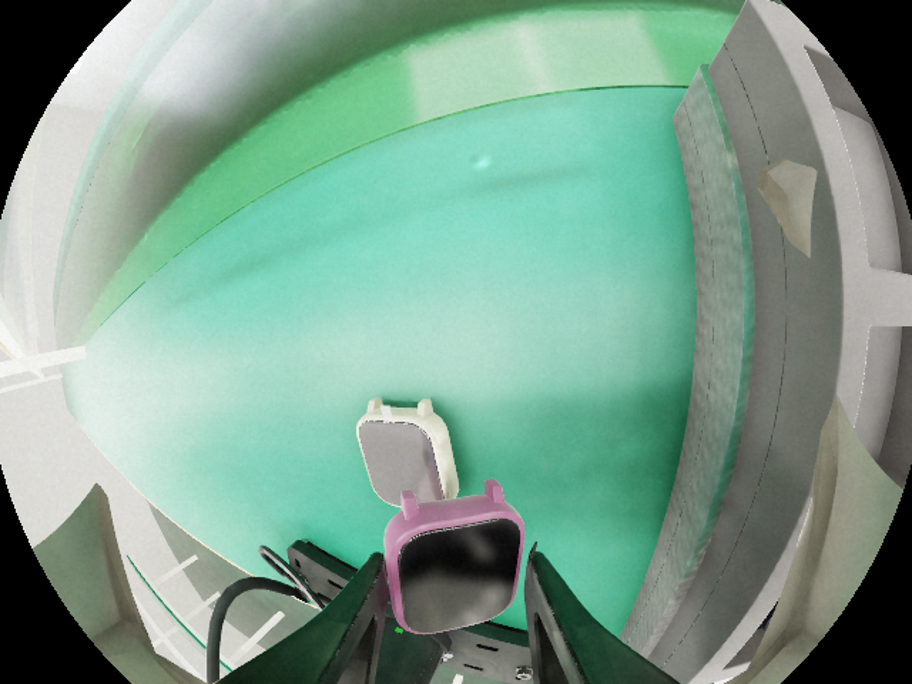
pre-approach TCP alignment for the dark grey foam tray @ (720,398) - right by 0.09 m, up by 0.05 m
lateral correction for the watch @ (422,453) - left
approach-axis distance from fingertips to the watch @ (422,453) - 0.05 m
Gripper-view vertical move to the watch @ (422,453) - up
